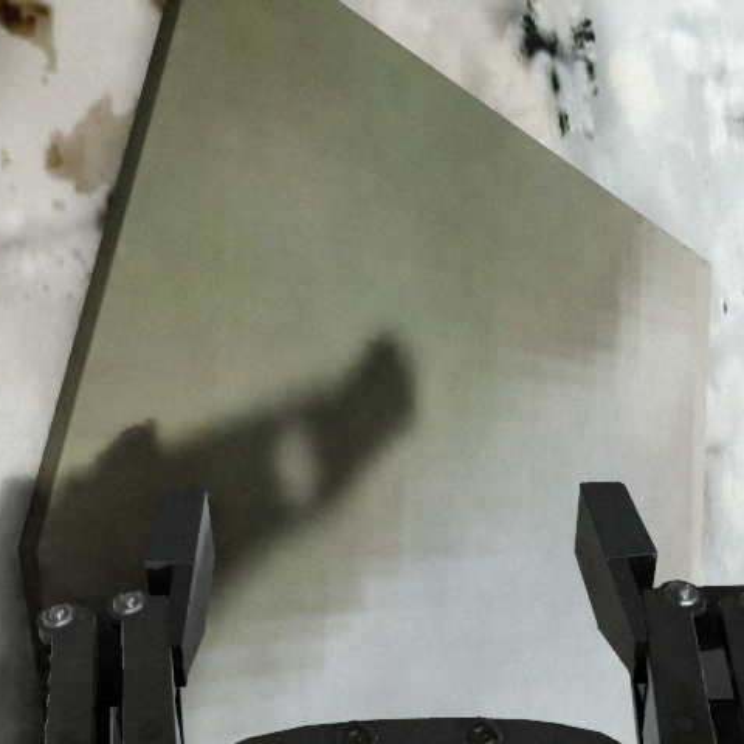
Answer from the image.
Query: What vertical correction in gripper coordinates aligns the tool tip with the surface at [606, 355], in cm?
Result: It's 4.4cm down.
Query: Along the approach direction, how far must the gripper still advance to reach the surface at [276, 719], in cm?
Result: Approx. 1.8cm.
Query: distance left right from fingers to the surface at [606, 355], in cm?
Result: Estimate: 7.5cm right.
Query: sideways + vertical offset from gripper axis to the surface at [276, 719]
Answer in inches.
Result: Shift 0.8in left and 2.6in down.
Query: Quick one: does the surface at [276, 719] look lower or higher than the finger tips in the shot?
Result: In the shot, the surface at [276, 719] appears lower than the finger tips.
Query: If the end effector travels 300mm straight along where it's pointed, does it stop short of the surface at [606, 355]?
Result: no
